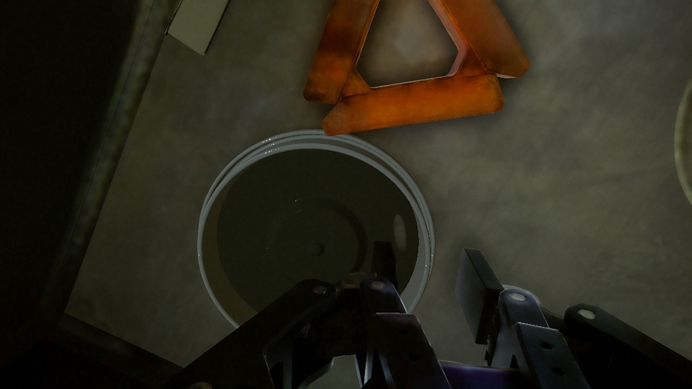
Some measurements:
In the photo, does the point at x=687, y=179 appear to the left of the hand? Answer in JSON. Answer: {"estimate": false}
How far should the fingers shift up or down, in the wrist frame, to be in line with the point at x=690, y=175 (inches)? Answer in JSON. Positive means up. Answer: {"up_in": 1.5}
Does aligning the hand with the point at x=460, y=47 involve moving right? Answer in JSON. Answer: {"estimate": true}
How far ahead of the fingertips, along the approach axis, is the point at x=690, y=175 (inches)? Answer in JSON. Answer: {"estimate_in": 0.7}
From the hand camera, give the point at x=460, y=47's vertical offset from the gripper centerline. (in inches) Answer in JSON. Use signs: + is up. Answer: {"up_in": 3.6}
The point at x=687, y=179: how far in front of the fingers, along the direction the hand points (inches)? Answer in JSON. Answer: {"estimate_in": 0.7}
